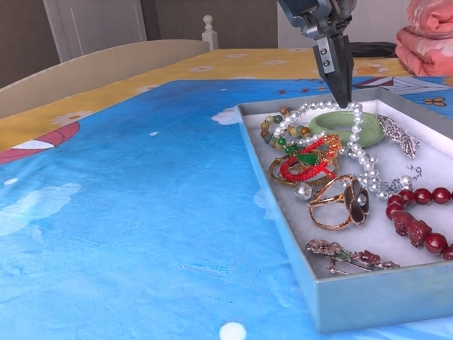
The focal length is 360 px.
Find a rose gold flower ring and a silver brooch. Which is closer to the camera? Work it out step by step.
Rose gold flower ring: pixel (358, 202), depth ≈ 23.6 cm
Silver brooch: pixel (393, 139), depth ≈ 34.1 cm
Depths: 23.6 < 34.1
Answer: rose gold flower ring
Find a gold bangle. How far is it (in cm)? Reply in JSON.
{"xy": [271, 173], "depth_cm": 31.6}
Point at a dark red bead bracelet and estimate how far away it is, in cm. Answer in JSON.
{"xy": [402, 218], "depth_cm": 22.3}
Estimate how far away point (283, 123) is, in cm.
32.2
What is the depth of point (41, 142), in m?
0.48
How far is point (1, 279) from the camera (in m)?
0.23
